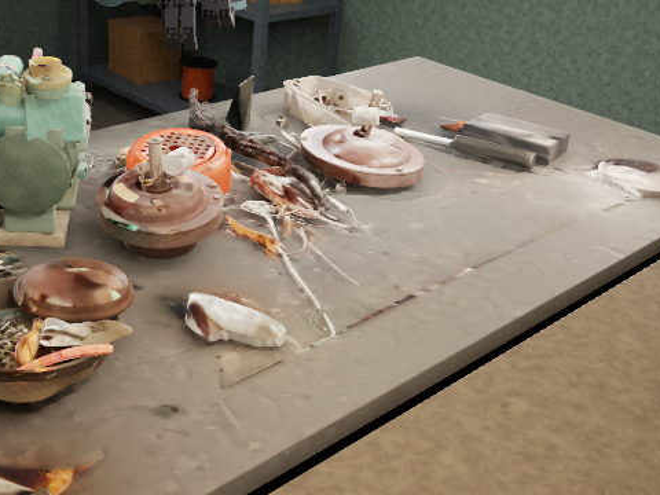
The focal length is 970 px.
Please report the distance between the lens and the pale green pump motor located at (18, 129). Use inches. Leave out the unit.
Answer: 43.9
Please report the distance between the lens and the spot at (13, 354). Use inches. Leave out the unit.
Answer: 36.7
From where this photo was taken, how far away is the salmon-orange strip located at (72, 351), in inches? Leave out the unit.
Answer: 36.0
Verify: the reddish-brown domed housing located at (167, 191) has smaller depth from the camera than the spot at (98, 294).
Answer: no
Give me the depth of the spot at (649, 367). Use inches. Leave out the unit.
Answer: 44.1
